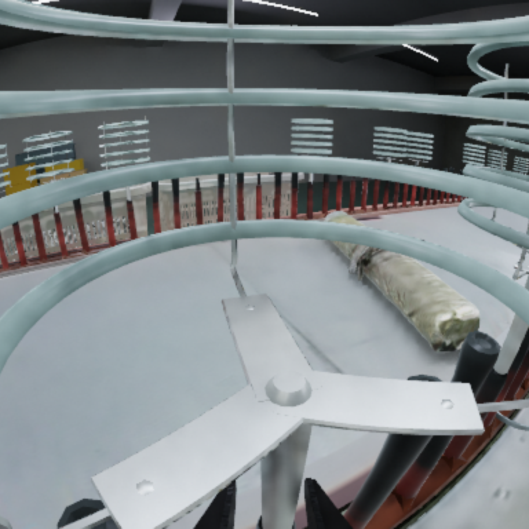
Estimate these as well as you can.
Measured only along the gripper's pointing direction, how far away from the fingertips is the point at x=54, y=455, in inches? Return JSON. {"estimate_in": 4.3}
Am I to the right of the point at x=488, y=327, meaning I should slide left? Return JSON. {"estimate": false}
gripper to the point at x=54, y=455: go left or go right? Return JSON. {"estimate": "left"}
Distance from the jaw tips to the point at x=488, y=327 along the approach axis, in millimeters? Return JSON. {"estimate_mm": 289}
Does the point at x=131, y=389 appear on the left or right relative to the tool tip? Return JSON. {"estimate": "left"}
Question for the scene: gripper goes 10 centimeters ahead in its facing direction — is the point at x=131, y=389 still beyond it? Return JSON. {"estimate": true}
